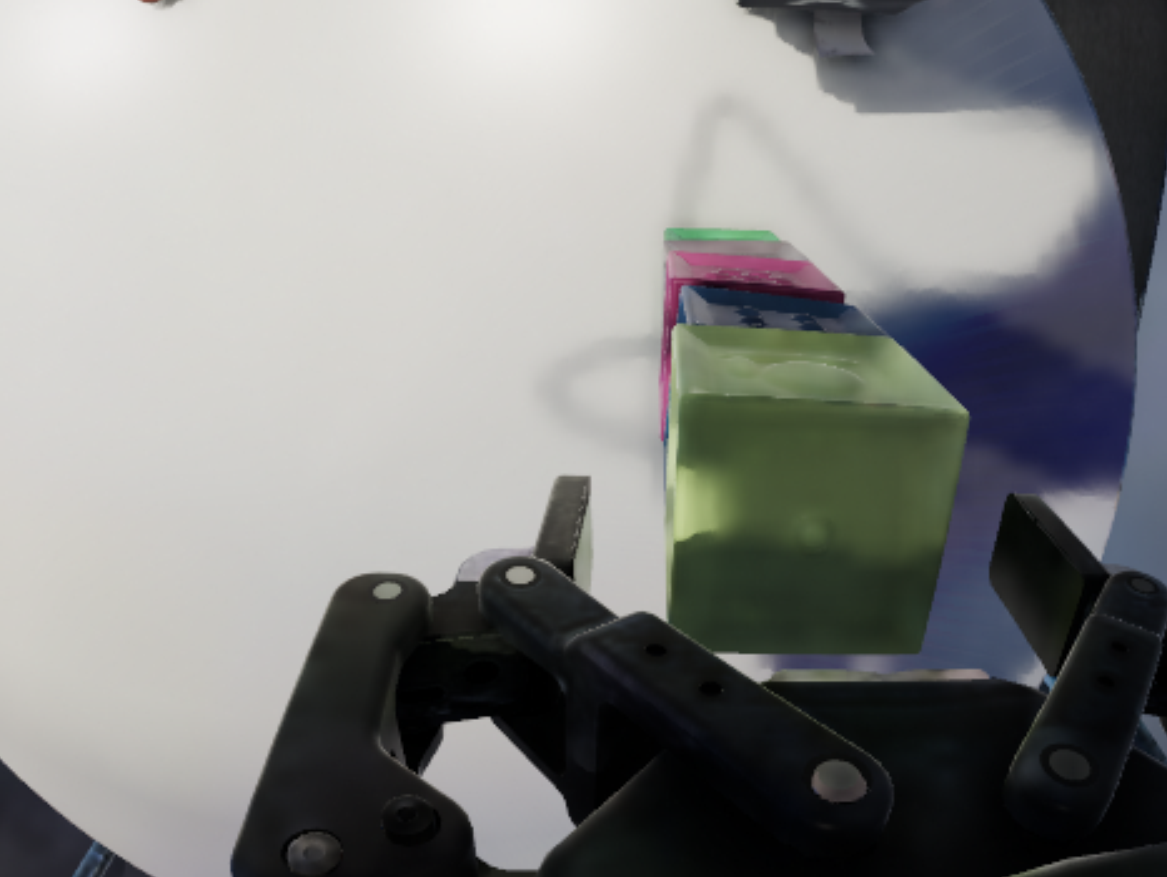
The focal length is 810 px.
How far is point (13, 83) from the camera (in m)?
0.338
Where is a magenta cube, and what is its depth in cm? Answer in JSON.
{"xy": [724, 274], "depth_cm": 25.6}
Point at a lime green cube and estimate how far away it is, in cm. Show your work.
Pixel: (797, 539)
Edge pixels: (666, 487), (953, 499)
Apparent size = sqrt((953 - 666)**2 + (499 - 487)**2) = 287 px
True size ~ 5.4 cm
Depth = focal length * true size / apparent size = 810 * 5.4 / 287 = 15.2 cm
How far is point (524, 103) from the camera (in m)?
0.355
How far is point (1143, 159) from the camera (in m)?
0.998
